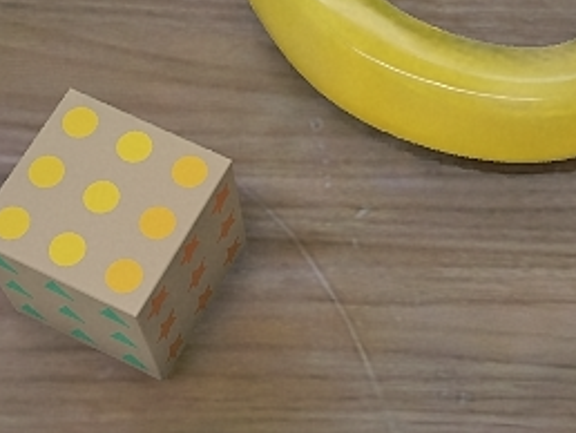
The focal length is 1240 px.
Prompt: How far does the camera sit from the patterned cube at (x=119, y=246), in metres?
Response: Approximately 0.36 metres.

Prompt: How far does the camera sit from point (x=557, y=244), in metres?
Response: Approximately 0.41 metres.

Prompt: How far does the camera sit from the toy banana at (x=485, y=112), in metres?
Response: Approximately 0.40 metres.

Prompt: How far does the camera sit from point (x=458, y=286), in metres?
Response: Approximately 0.41 metres.

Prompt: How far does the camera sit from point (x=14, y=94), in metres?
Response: Approximately 0.45 metres.

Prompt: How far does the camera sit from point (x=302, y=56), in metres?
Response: Approximately 0.42 metres.

